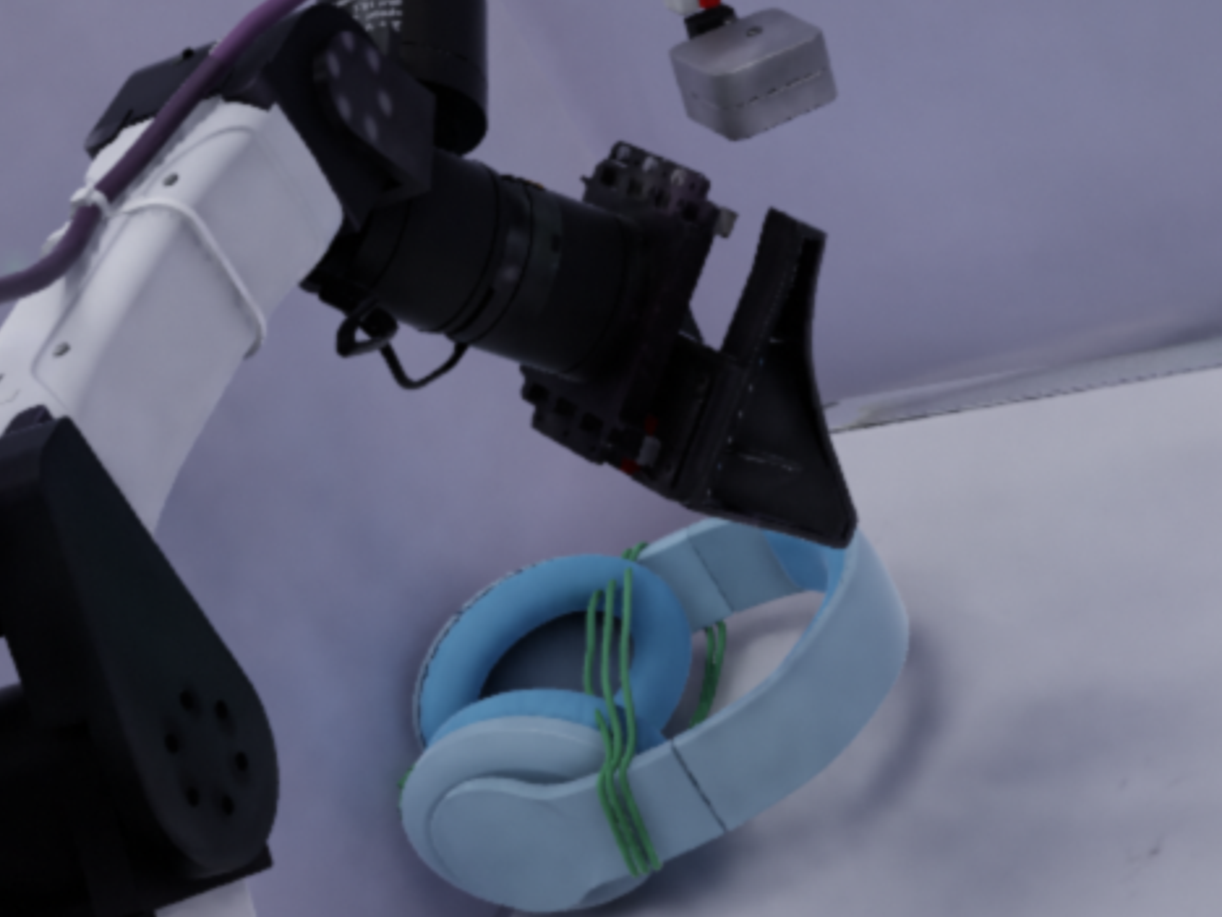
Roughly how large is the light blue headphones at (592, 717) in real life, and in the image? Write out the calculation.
Real span ≈ 20.9 cm
Opposite edges: (404, 830), (874, 550)
Span in pixels = sqrt((874 - 404)^2 + (830 - 550)^2) = 547 px
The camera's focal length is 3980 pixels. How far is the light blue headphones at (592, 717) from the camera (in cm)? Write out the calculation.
Depth = focal length * real span / span in pixels = 3980 * 20.9 / 547 = 152.1 cm
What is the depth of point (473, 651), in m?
1.56
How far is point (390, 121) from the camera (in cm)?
121.1
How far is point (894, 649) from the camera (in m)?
1.50
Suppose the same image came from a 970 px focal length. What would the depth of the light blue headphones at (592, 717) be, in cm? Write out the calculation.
Depth = focal length * real span / span in pixels = 970 * 20.9 / 547 = 37.1 cm
